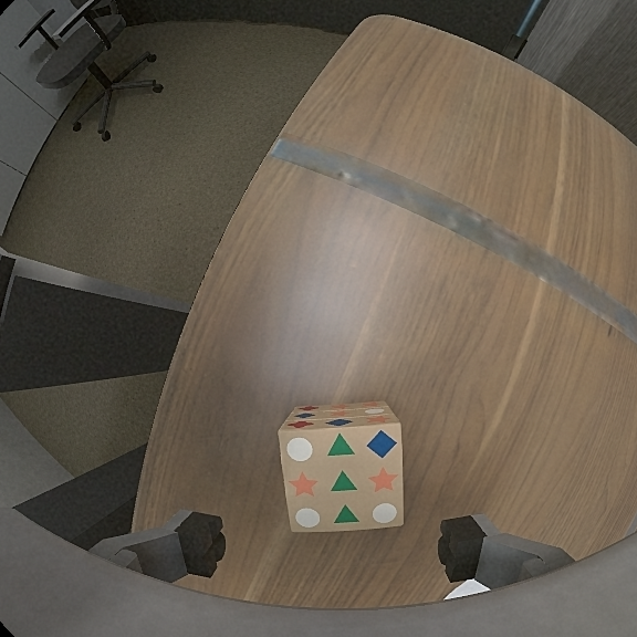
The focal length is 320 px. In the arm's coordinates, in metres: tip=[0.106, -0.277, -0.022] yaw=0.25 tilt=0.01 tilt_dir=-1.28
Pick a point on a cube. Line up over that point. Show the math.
Cube: at (362, 461)
Spot straight below the gripper: (333, 487)
Gap right in the picture ~ 0.013 m
Gap up in the picture ~ 0.013 m
Picture right, in the arm's axes = (cos(yaw), sin(yaw)) = (cos(0.25), sin(0.25)) = (0.969, 0.247)
Picture up, in the arm's axes = (-sin(yaw), cos(yaw)) = (-0.247, 0.969)
Move = gap right * picture right + gap up * picture up = 0.013 * (0.969, 0.247) + 0.013 * (-0.247, 0.969) = (0.009, 0.016) m
New position = tip + move = (0.106, -0.277) + (0.009, 0.016) = (0.115, -0.261) m
Distance to move = sqrt(0.009**2 + 0.016**2) = 0.018 m
Already lined up (within 0.02 m)? 0.018 < 0.02, so yes
